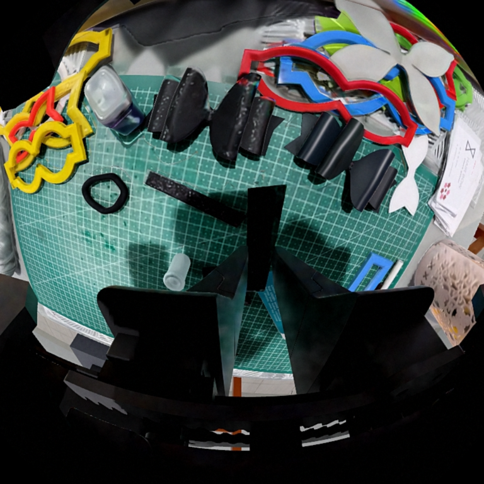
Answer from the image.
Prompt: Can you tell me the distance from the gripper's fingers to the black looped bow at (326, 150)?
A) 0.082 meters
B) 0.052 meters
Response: A

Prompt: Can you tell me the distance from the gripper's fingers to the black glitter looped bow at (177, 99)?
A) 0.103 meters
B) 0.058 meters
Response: A

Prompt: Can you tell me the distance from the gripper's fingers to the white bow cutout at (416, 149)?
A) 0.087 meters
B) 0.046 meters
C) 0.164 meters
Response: C

